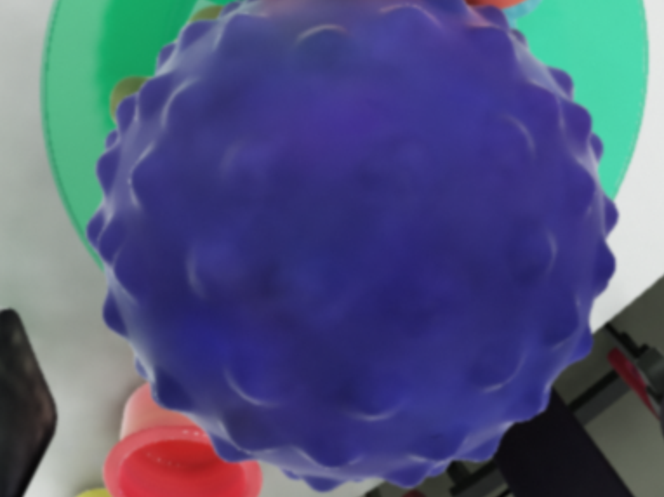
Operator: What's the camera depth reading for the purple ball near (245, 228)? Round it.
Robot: 6 centimeters or so.
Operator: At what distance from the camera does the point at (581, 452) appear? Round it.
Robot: The camera is 35 centimeters from the point at (581, 452).
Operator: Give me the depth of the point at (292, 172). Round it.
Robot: About 6 centimeters.
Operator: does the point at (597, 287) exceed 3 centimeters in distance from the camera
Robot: yes
